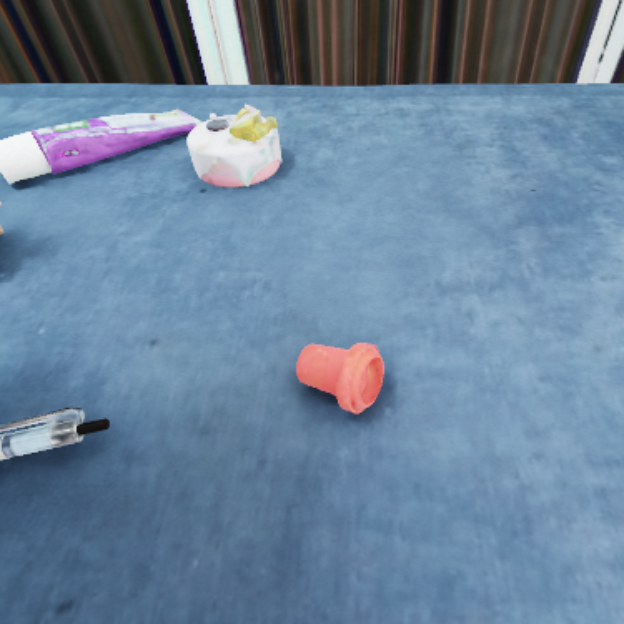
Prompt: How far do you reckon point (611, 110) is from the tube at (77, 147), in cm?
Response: 48.2 cm

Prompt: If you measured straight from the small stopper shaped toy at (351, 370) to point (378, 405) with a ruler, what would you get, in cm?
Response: 3.2 cm

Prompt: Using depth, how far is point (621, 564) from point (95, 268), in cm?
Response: 30.8 cm

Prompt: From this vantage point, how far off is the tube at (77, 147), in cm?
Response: 37.5 cm

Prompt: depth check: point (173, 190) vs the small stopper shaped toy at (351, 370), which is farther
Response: point (173, 190)

